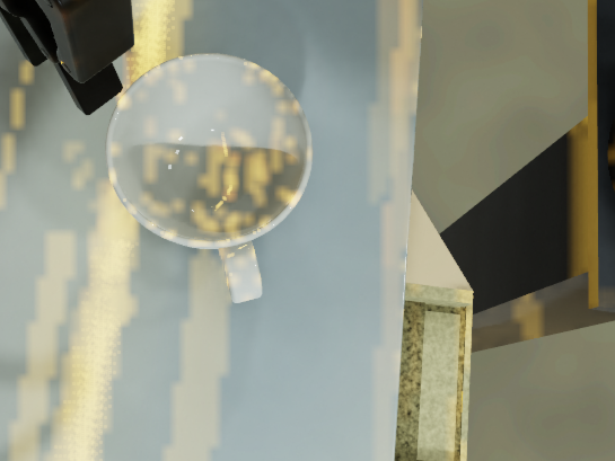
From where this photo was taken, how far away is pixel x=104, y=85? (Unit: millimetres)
315 mm.
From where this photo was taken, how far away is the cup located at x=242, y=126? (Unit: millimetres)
422 mm.
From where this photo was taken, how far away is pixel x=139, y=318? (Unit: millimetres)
408 mm.
